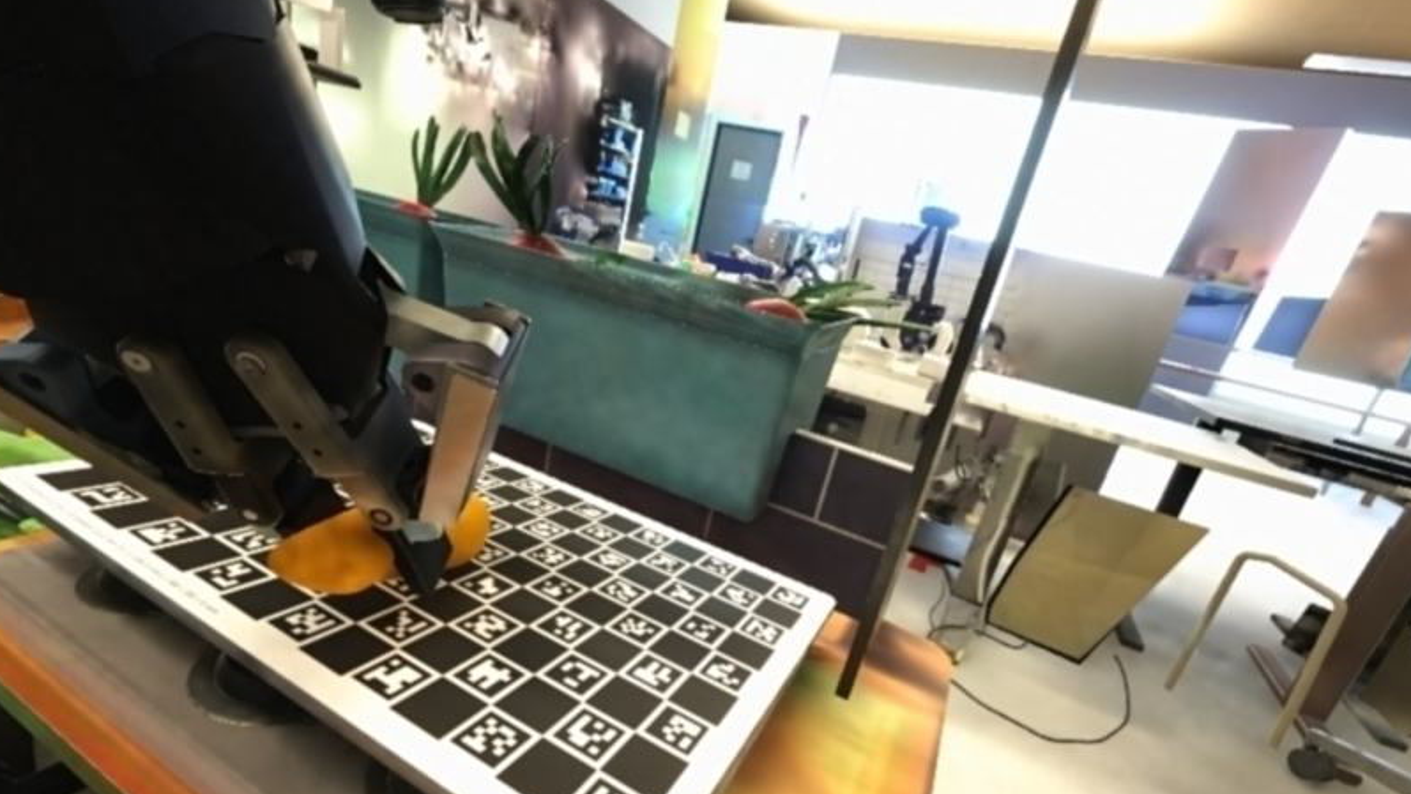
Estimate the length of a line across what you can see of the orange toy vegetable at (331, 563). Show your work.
Real size ≈ 2.2 cm
Endpoints: (318, 523), (342, 594)
Size in pixels = sqrt((342 - 318)^2 + (594 - 523)^2) = 75 px
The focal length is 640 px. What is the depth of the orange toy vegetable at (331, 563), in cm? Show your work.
Depth = focal length * real size / size in pixels = 640 * 2.2 / 75 = 18.8 cm
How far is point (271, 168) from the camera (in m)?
0.121
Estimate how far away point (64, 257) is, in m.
0.108
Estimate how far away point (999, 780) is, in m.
1.113
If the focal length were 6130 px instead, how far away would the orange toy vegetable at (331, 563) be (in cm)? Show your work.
Depth = focal length * real size / size in pixels = 6130 * 2.2 / 75 = 179.8 cm
